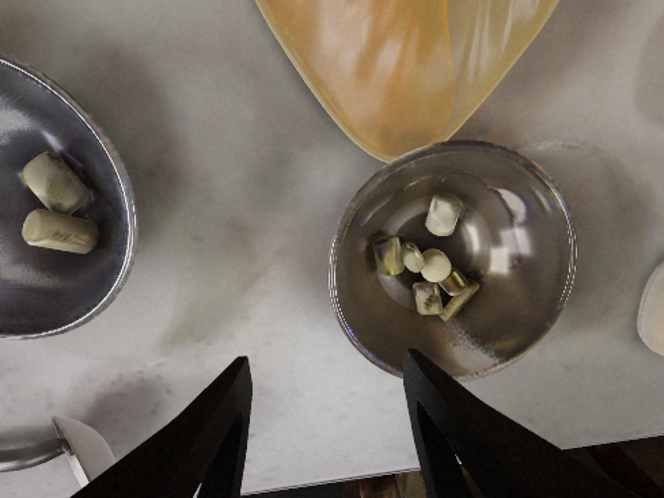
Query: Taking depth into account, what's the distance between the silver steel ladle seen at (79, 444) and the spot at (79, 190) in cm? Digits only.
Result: 15.9
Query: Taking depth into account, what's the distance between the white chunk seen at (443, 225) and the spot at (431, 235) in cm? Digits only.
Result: 2.1
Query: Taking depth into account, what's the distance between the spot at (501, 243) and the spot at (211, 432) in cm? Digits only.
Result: 22.3
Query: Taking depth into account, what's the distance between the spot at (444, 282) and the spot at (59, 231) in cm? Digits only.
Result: 24.1
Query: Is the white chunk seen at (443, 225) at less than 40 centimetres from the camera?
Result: yes
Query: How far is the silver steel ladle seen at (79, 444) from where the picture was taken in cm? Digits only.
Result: 22.6
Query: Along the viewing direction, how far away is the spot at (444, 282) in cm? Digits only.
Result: 24.4
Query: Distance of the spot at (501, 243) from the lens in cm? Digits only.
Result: 24.1
